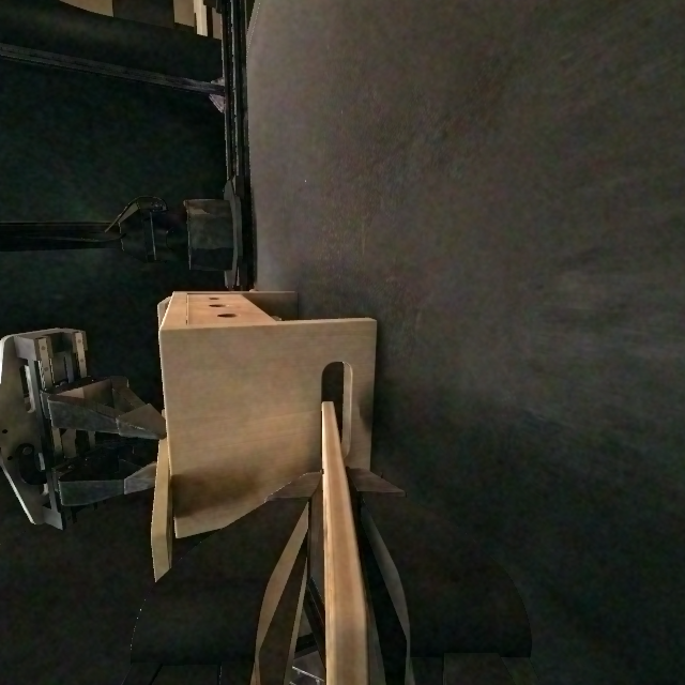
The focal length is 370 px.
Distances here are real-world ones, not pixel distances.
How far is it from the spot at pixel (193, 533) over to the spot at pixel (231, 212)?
About 57.0 centimetres apart.
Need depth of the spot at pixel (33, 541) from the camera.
Its depth is about 51.8 centimetres.
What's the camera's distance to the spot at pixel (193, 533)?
About 22.0 centimetres.
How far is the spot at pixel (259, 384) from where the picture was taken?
That's 21.5 centimetres.
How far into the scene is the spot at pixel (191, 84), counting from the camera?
75.9 centimetres or so.
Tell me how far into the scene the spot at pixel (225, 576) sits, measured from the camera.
The camera is 6.7 centimetres from the spot at pixel (225, 576).
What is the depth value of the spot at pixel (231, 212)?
Roughly 66.0 centimetres.
